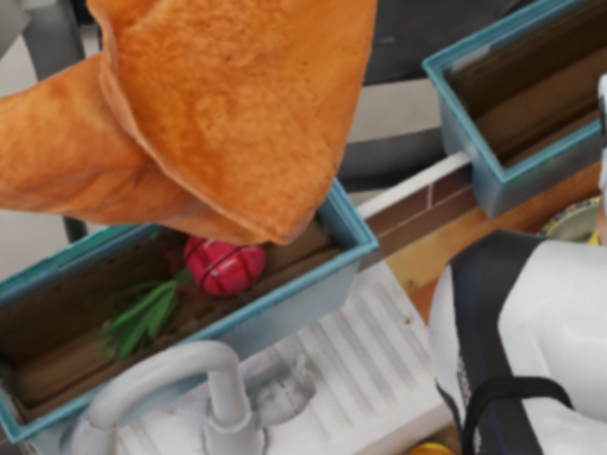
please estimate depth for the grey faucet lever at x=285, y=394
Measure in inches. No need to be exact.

48 in

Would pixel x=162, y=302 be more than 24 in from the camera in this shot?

yes

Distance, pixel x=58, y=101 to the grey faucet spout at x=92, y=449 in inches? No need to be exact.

14 in

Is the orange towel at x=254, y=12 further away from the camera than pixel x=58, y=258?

no

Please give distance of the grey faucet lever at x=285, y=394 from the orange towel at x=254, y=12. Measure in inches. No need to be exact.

18 in

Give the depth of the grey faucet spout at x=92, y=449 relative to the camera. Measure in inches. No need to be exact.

43 in

